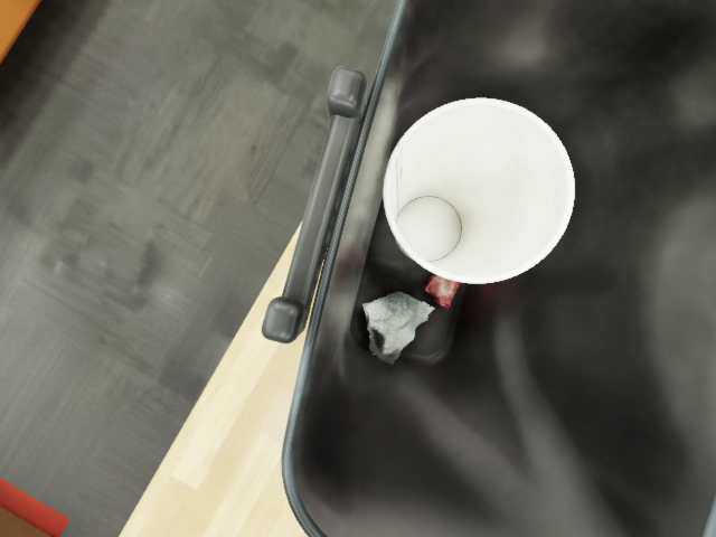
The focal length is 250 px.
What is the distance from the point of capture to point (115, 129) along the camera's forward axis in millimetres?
968

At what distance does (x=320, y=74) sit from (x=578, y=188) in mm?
1126

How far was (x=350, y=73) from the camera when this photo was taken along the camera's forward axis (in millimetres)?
66

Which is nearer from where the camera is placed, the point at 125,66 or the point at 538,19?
the point at 538,19

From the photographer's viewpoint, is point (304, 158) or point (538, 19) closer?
point (538, 19)

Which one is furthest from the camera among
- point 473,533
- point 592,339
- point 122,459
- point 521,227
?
point 122,459

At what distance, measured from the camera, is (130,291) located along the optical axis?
957mm

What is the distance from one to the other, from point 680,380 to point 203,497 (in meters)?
0.343

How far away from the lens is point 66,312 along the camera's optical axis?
956 millimetres

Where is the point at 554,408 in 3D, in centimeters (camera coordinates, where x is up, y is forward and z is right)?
(-6.7, 12.0, 9.4)

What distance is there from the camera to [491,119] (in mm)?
127

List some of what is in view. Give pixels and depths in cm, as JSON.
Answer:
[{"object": "crumpled paper", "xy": [399, 322], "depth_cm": 20.4}, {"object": "white bowl", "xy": [493, 163], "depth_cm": 15.4}]

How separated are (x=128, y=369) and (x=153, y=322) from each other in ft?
0.664

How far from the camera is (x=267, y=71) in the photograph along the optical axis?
971mm

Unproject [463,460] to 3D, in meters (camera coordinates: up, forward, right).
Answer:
(-0.091, 0.119, 0.050)

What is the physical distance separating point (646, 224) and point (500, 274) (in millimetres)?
57

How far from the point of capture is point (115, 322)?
0.955 m

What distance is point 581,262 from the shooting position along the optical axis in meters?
0.126
